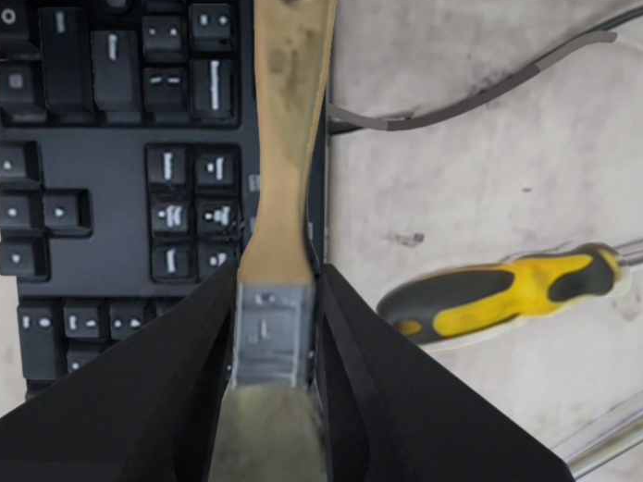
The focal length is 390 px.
* **sensor-to-yellow black screwdriver at <471, 298> distance:** 0.16 m
* **TCP lateral offset to the yellow black screwdriver at <471, 298>:** 0.08 m to the right
